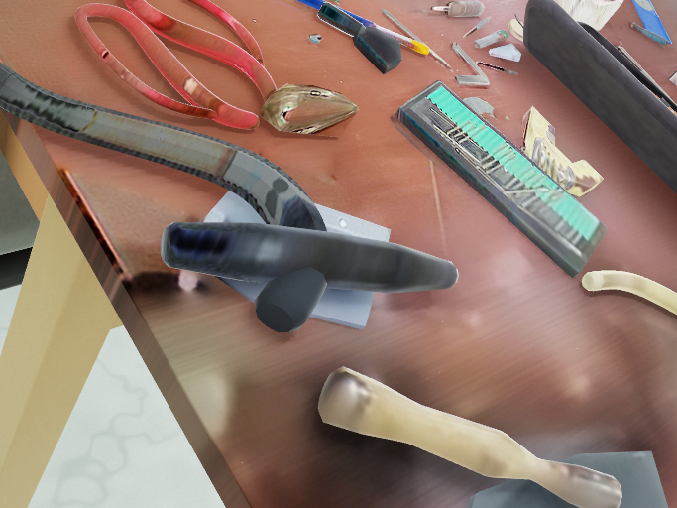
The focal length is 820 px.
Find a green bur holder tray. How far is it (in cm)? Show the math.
Position in the image: (530, 200)
Edge pixels: (416, 95), (591, 254)
Size in pixels = sqrt((591 - 416)^2 + (254 - 95)^2) = 236 px
Real size ≈ 15.3 cm
Distance from the camera = focal length * real size / size in pixels = 820 * 15.3 / 236 = 53.2 cm
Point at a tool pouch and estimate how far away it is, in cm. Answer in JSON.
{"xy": [637, 127], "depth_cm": 60.0}
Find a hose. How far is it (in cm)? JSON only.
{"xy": [77, 123], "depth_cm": 38.5}
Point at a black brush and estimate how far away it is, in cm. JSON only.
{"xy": [381, 47], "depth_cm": 55.4}
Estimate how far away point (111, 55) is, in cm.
42.8
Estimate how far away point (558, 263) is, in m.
0.510
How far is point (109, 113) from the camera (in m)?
0.391
